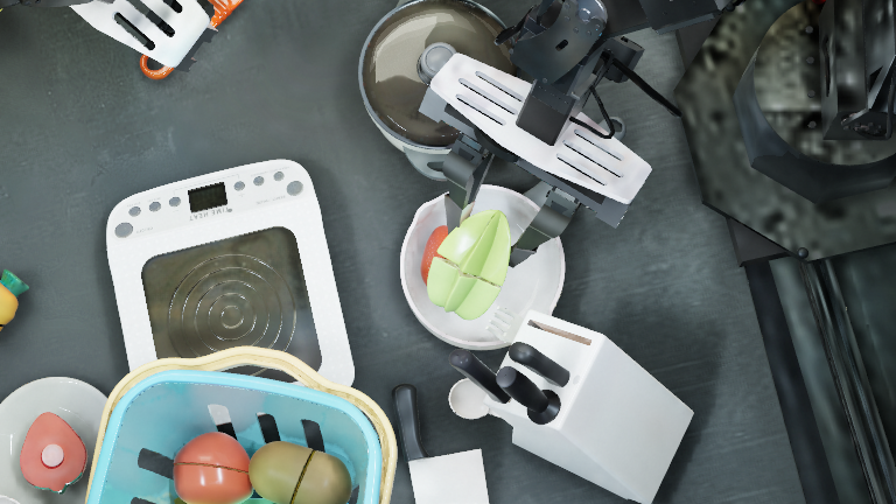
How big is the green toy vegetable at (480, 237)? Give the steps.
True size ≈ 4.8 cm
Endpoints: (468, 273), (491, 209)
Size in the image = √((491 - 468)² + (273 - 209)²) = 68 px
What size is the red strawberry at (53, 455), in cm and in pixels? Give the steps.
True size ≈ 4.9 cm
Endpoints: (37, 488), (69, 424)
Size in the image = √((69 - 37)² + (488 - 424)²) = 72 px
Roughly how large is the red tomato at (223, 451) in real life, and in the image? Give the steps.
True size ≈ 4.4 cm
Endpoints: (182, 446), (247, 454)
Size in the image = √((247 - 182)² + (454 - 446)²) = 65 px
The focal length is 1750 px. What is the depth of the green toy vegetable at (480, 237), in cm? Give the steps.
Depth = focal length · true size / size in the image = 1750 · 4.8 / 68 = 123.5 cm
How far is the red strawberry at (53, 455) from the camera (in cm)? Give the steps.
Depth = focal length · true size / size in the image = 1750 · 4.9 / 72 = 119.1 cm
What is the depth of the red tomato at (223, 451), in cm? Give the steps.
Depth = focal length · true size / size in the image = 1750 · 4.4 / 65 = 118.5 cm
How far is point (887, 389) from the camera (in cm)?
123.6
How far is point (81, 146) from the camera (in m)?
1.299
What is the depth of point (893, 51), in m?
1.074
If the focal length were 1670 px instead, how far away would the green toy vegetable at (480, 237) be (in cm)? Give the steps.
Depth = focal length · true size / size in the image = 1670 · 4.8 / 68 = 117.9 cm
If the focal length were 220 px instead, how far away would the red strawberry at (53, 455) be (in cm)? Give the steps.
Depth = focal length · true size / size in the image = 220 · 4.9 / 72 = 15.0 cm
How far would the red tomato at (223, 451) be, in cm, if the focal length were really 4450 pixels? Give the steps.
Depth = focal length · true size / size in the image = 4450 · 4.4 / 65 = 301.2 cm
